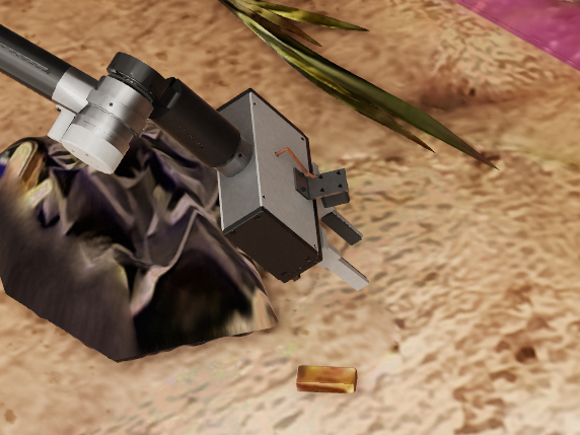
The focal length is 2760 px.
In this picture, how far from the camera is the green leafy plant cutting near (299, 58)? 2.77 m
does pixel (78, 315) exceed 4.9 m in distance from the camera no
What's the distance from my viewpoint to pixel (436, 37)? 2.80 m
Please report the distance between the lens and pixel (35, 168). 2.63 m
Along the viewing direction, how far away is the small yellow brown block near (316, 376)? 2.47 m
